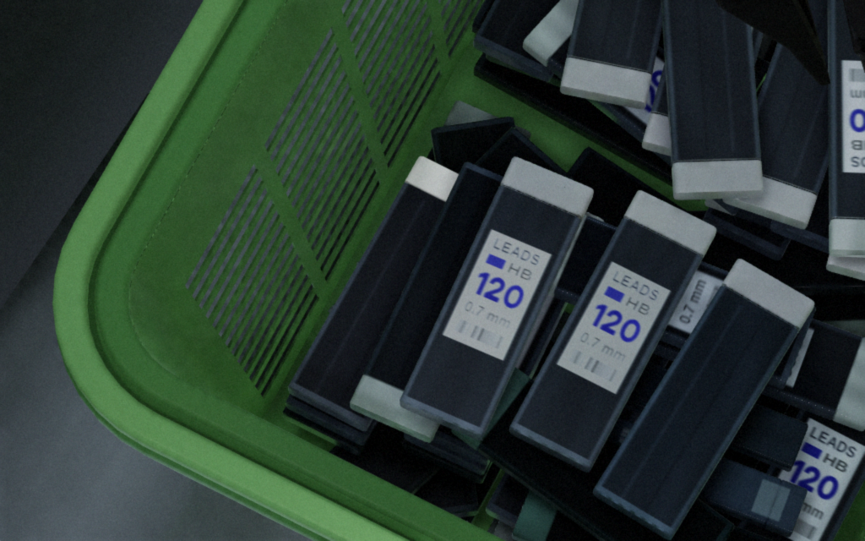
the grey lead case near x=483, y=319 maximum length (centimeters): 9.0
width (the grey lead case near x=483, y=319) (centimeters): 3.2
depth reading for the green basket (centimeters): 97.9
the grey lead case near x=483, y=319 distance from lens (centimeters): 110.3
